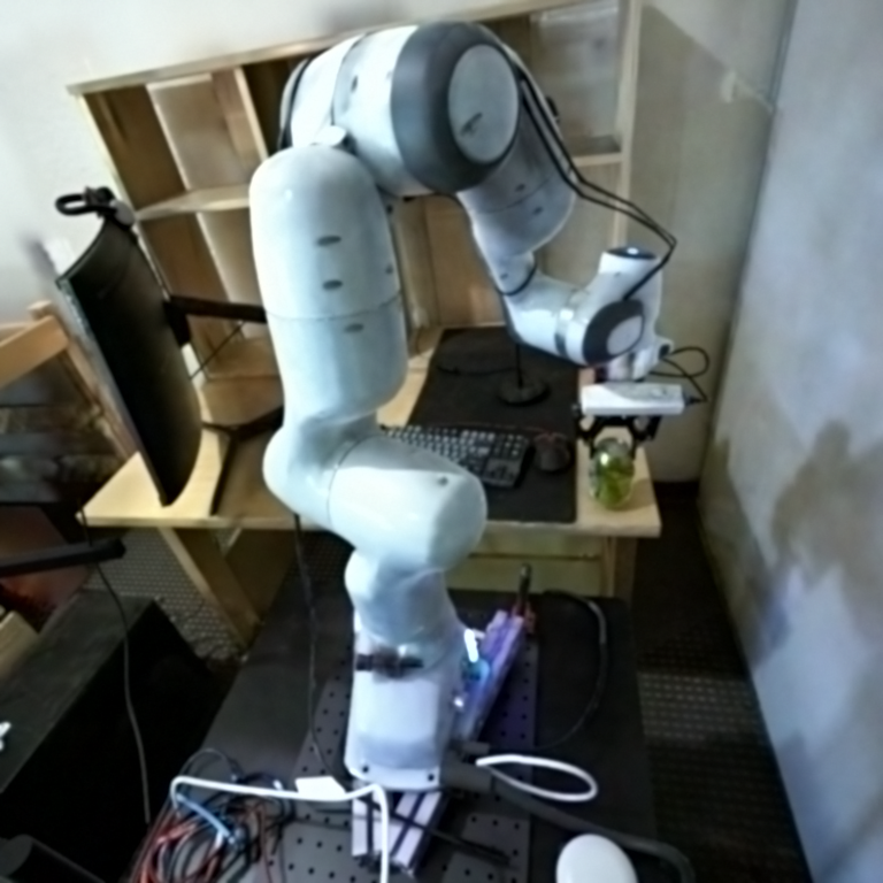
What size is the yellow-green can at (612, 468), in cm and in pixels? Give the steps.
Actual span ≈ 12.6 cm
Edges: (612, 436), (612, 507)
Span in pixels = 507 - 436 = 71 px
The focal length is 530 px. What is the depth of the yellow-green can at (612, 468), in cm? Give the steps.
Depth = focal length * actual span / span in pixels = 530 * 12.6 / 71 = 94.1 cm
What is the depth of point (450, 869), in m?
0.591
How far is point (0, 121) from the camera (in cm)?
154.1
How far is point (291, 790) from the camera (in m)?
0.681
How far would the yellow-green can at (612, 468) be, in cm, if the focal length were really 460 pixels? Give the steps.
Depth = focal length * actual span / span in pixels = 460 * 12.6 / 71 = 81.6 cm
